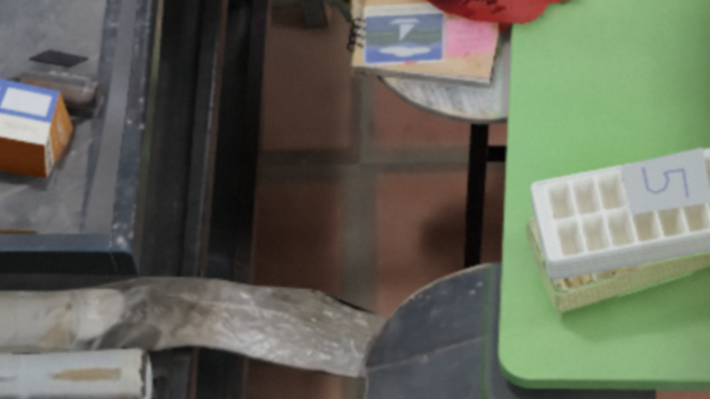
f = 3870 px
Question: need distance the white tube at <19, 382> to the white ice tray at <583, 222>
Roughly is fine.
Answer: approx. 0.6 m

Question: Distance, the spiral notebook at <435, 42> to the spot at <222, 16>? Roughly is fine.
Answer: approx. 0.3 m

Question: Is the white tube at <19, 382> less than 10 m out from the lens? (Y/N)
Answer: Y

